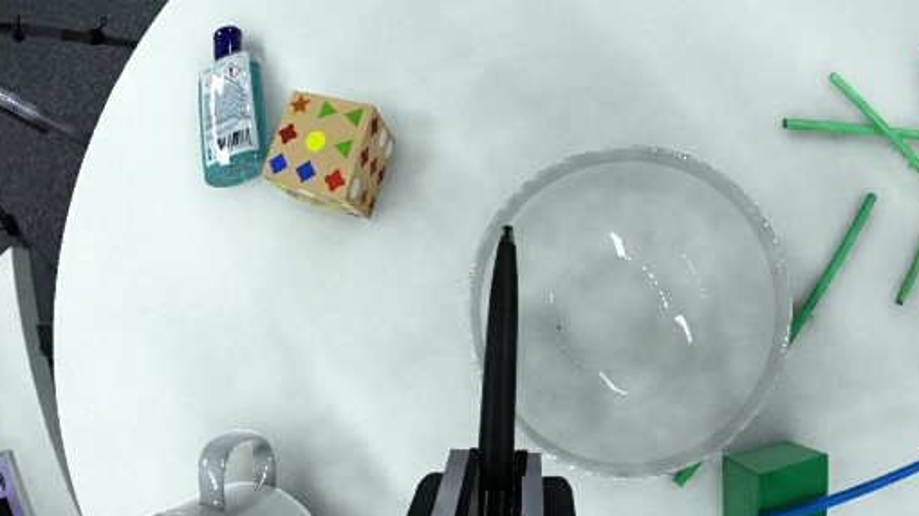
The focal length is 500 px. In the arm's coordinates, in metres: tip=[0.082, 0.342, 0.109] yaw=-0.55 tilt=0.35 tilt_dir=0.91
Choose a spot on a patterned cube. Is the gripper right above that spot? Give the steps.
Patterned cube: pixel (352, 152)
Spot straight below the gripper: (503, 415)
Error right in the picture ≈ -0.080 m
Error up in the picture ≈ 0.126 m
Picture right, in the arm's axes = (cos(yaw), sin(yaw)) = (cos(-0.55), sin(-0.55)) = (0.853, -0.523)
Picture up, in the arm's axes = (-sin(yaw), cos(yaw)) = (0.523, 0.853)
Move = error right × picture right + error up × picture up = -0.080 × (0.853, -0.523) + 0.126 × (0.523, 0.853) = (-0.002, 0.149) m
Goal = tip + move = (0.082, 0.342) + (-0.002, 0.149) = (0.080, 0.491) m
Distance to move = √((-0.002)² + 0.149²) = 0.149 m
Lined up (within 0.02 m)? 0.149 ≥ 0.02, so no
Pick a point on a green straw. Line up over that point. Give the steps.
Green straw: pixel (867, 107)
Spot straight below the gripper: (503, 415)
Error right in the picture ≈ 0.270 m
Error up in the picture ≈ 0.183 m
Picture right, in the arm's axes = (cos(yaw), sin(yaw)) = (cos(-0.55), sin(-0.55)) = (0.853, -0.523)
Picture up, in the arm's axes = (-sin(yaw), cos(yaw)) = (0.523, 0.853)
Move = error right × picture right + error up × picture up = 0.270 × (0.853, -0.523) + 0.183 × (0.523, 0.853) = (0.326, 0.015) m
Goal = tip + move = (0.082, 0.342) + (0.326, 0.015) = (0.408, 0.357) m
Distance to move = √(0.326² + 0.015²) = 0.326 m
Lined up already (within 0.02 m)? 0.326 ≥ 0.02, so no
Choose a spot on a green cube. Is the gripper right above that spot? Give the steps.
Green cube: pixel (786, 486)
Spot straight below the gripper: (503, 415)
Error right in the picture ≈ 0.154 m
Error up in the picture ≈ -0.059 m
Picture right, in the arm's axes = (cos(yaw), sin(yaw)) = (cos(-0.55), sin(-0.55)) = (0.853, -0.523)
Picture up, in the arm's axes = (-sin(yaw), cos(yaw)) = (0.523, 0.853)
Move = error right × picture right + error up × picture up = 0.154 × (0.853, -0.523) + (-0.059) × (0.523, 0.853) = (0.101, -0.131) m
Goal = tip + move = (0.082, 0.342) + (0.101, -0.131) = (0.183, 0.211) m
Distance to move = √(0.101² + (-0.131)²) = 0.165 m
Lined up (within 0.02 m)? 0.165 ≥ 0.02, so no
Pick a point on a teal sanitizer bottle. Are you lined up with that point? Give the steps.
Teal sanitizer bottle: pixel (235, 139)
Spot straight below the gripper: (503, 415)
Error right in the picture ≈ -0.169 m
Error up in the picture ≈ 0.144 m
Picture right, in the arm's axes = (cos(yaw), sin(yaw)) = (cos(-0.55), sin(-0.55)) = (0.853, -0.523)
Picture up, in the arm's axes = (-sin(yaw), cos(yaw)) = (0.523, 0.853)
Move = error right × picture right + error up × picture up = -0.169 × (0.853, -0.523) + 0.144 × (0.523, 0.853) = (-0.069, 0.211) m
Goal = tip + move = (0.082, 0.342) + (-0.069, 0.211) = (0.013, 0.553) m
Distance to move = √((-0.069)² + 0.211²) = 0.222 m
Lined up (within 0.02 m)? 0.222 ≥ 0.02, so no
